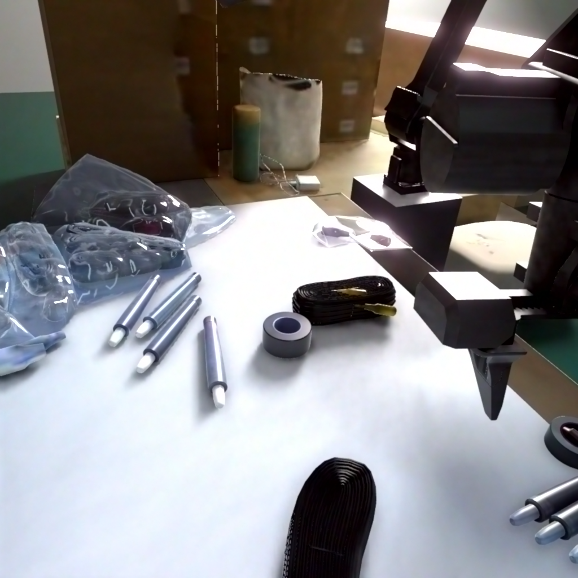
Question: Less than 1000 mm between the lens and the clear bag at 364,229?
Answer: yes

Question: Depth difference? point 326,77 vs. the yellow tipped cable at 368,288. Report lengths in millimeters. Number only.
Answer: 967

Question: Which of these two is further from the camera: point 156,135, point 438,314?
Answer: point 156,135

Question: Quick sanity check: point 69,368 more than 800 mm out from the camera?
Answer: no

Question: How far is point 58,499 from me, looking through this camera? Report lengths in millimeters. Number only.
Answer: 354

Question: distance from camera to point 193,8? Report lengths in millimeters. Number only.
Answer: 1092

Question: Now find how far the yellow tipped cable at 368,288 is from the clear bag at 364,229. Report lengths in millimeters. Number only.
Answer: 216

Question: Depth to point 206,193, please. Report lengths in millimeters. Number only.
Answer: 1227

